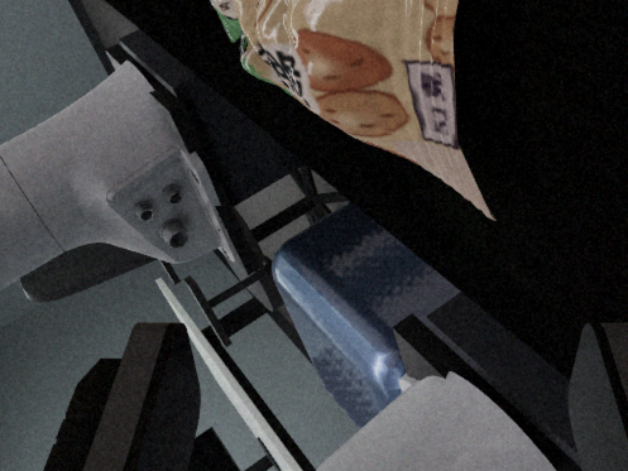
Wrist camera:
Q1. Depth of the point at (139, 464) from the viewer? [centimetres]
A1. 9.9 cm.

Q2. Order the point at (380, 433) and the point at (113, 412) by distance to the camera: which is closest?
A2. The point at (113, 412).

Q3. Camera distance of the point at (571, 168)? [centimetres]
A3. 21.3 cm.

